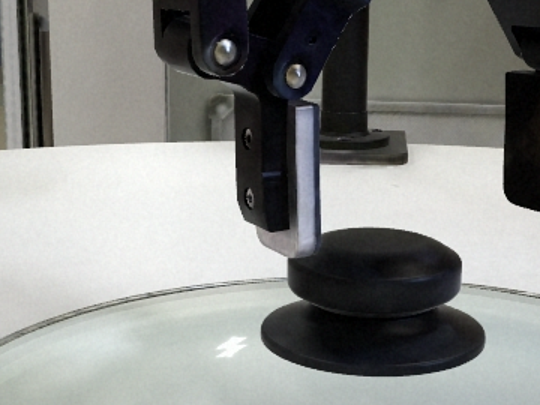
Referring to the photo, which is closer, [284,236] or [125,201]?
[284,236]

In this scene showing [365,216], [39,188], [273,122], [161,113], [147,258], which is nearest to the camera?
[273,122]

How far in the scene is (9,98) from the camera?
1.825 meters

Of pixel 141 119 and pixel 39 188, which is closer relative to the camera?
pixel 39 188

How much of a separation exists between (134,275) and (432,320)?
0.204 meters

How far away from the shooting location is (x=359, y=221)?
0.589 meters

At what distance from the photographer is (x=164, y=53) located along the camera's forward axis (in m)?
0.281

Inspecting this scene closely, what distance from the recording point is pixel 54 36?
5.759ft

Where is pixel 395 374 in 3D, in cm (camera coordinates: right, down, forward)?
(3.0, 4.2, 30.1)

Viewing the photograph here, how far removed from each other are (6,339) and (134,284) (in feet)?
0.355

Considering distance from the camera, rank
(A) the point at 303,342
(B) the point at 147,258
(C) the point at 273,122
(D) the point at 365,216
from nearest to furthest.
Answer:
(C) the point at 273,122, (A) the point at 303,342, (B) the point at 147,258, (D) the point at 365,216

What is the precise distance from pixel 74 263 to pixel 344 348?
0.231 meters

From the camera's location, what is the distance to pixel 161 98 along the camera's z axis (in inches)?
69.06

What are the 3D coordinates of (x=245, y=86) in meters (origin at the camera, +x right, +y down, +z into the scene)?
(-0.006, -0.026, 0.279)

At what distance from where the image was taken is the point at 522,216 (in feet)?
1.967

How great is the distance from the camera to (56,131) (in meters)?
1.786

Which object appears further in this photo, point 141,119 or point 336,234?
point 141,119

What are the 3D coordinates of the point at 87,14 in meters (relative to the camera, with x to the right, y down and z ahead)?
(-0.256, -0.264, 1.741)

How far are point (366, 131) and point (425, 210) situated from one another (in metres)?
0.145

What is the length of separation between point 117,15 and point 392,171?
109.8 centimetres

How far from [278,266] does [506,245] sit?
0.107m

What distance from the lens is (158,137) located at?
5.799 ft

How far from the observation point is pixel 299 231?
0.289m
